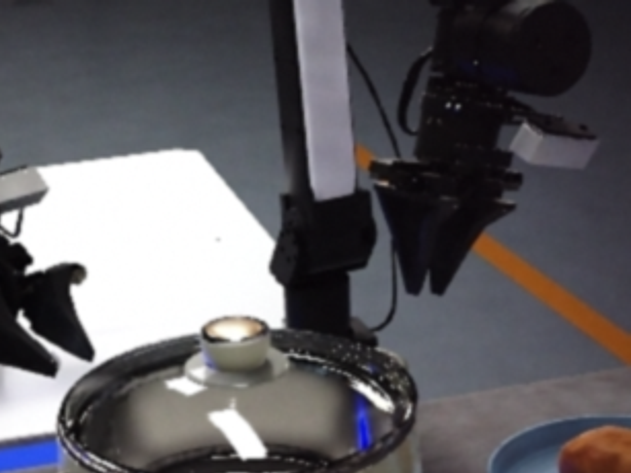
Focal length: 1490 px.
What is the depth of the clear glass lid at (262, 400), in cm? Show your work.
True span ≈ 23.4 cm
Edges: (60, 412), (417, 392)
Span in pixels = √((417 - 60)² + (412 - 392)²) = 358 px
Distance from the camera = focal length × true span / span in pixels = 1490 × 23.4 / 358 = 97.4 cm
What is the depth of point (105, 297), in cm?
153.4
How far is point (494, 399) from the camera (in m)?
1.268
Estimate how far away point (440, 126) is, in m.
1.040
